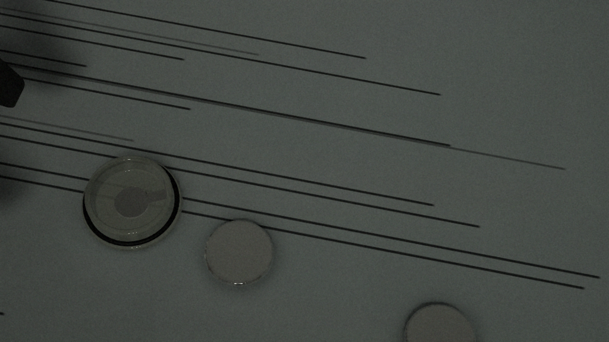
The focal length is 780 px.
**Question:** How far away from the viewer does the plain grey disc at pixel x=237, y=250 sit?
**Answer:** ~22 cm

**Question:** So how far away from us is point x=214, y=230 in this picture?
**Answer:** ~23 cm

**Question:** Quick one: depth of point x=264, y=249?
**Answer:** ~23 cm

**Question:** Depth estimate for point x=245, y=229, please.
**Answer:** ~23 cm

